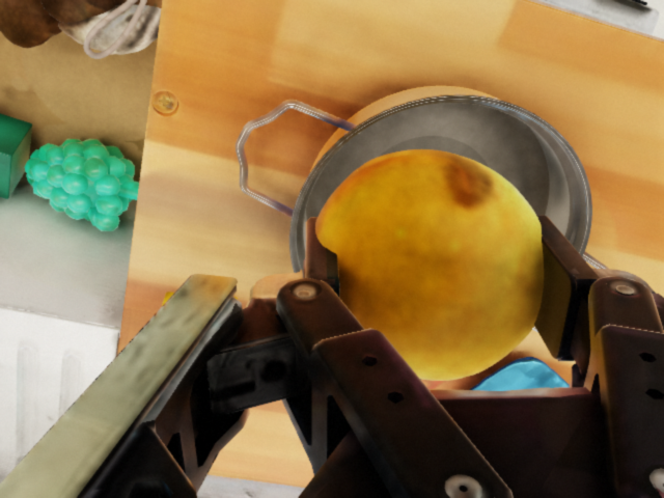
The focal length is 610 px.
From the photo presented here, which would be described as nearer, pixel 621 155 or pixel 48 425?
pixel 621 155

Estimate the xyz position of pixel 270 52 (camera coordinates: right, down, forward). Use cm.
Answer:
(-2.0, -6.3, 19.7)

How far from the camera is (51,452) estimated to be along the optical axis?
0.078m

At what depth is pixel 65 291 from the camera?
0.265 metres

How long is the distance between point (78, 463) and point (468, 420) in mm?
55

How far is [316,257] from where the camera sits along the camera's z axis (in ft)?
0.458

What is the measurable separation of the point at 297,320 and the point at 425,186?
0.047m

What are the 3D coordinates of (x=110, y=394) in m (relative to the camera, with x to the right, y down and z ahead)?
(-0.032, 0.021, 0.088)

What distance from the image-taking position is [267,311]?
0.125 meters

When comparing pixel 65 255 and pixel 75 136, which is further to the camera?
pixel 75 136

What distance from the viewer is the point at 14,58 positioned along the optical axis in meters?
0.288

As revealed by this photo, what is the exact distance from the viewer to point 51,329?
0.830 ft

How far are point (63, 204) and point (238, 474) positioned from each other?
0.159 m

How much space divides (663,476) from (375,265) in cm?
7.3

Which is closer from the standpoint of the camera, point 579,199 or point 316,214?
point 579,199

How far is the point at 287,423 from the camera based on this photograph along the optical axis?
0.289 meters

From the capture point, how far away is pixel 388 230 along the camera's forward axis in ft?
0.444
